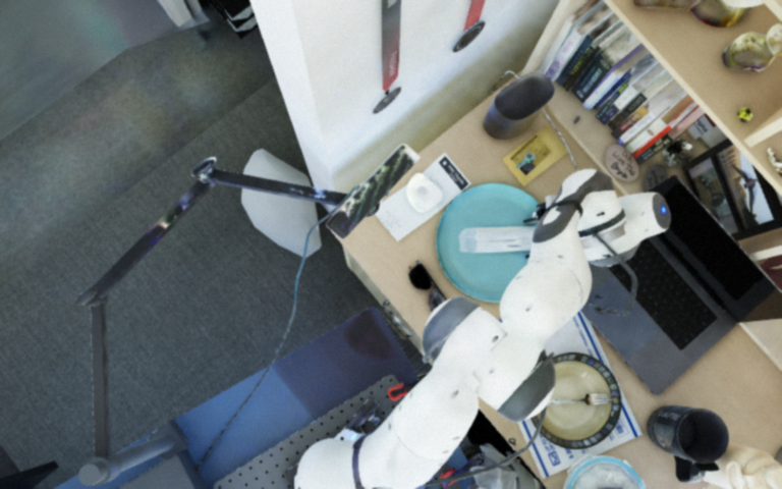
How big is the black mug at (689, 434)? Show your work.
Actual size ≈ 16.1 cm
Edge pixels: (669, 405), (715, 470)
Apparent size = √((715 - 669)² + (470 - 405)²) = 80 px
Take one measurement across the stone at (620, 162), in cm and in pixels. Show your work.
Actual size ≈ 8.9 cm
Edge pixels: (607, 149), (635, 178)
Apparent size = √((635 - 607)² + (178 - 149)²) = 40 px
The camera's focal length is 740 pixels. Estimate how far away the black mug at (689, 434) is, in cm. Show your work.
Distance from the camera = focal length × actual size / apparent size = 740 × 16.1 / 80 = 148.9 cm
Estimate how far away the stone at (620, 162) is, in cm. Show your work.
Distance from the camera = focal length × actual size / apparent size = 740 × 8.9 / 40 = 164.7 cm
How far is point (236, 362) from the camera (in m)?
2.352
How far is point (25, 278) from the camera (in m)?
2.374
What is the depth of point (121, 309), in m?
2.368
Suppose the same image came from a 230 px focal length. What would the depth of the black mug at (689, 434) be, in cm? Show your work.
Distance from the camera = focal length × actual size / apparent size = 230 × 16.1 / 80 = 46.3 cm
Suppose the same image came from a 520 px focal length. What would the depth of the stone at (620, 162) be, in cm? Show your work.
Distance from the camera = focal length × actual size / apparent size = 520 × 8.9 / 40 = 115.7 cm
